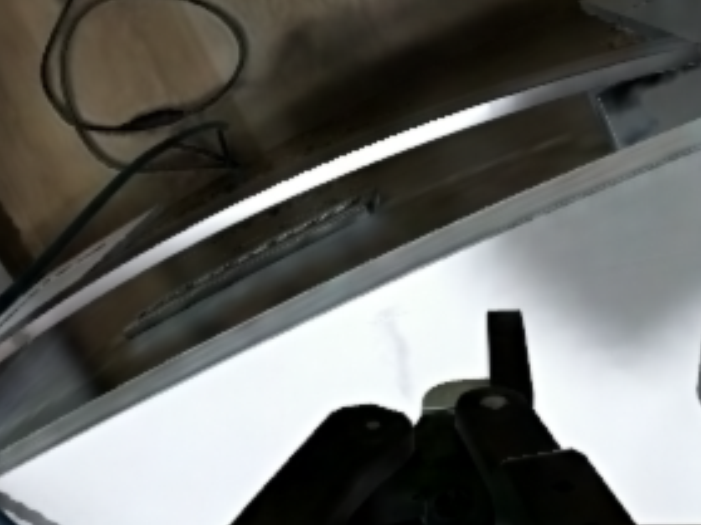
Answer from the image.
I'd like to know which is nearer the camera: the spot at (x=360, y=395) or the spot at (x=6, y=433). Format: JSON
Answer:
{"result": "spot at (x=360, y=395)"}
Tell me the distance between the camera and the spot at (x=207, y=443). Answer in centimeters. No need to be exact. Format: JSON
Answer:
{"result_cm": 28}
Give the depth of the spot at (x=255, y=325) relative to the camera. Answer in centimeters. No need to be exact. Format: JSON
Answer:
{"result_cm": 28}
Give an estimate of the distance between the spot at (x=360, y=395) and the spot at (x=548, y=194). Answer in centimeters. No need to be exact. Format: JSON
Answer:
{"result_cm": 9}
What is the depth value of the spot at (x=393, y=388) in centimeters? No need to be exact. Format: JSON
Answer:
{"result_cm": 27}
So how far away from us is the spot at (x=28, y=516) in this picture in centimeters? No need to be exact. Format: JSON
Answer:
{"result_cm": 31}
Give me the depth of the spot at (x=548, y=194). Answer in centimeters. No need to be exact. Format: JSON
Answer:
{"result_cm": 25}
